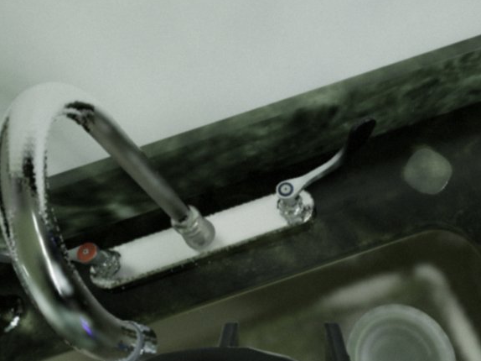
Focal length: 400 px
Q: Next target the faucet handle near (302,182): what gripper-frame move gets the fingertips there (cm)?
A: Right by 2.0 cm, then up by 2.8 cm, then forward by 22.4 cm
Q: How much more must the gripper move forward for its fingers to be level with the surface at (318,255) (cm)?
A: 24.0 cm
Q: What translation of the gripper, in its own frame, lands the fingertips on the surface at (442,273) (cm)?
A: Right by 20.5 cm, then down by 10.6 cm, then forward by 32.0 cm
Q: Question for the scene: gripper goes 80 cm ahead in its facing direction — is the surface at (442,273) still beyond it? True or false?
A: False
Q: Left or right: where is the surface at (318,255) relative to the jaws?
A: Right
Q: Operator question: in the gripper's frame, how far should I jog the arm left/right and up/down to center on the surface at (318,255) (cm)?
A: Right by 3.9 cm, then down by 5.3 cm
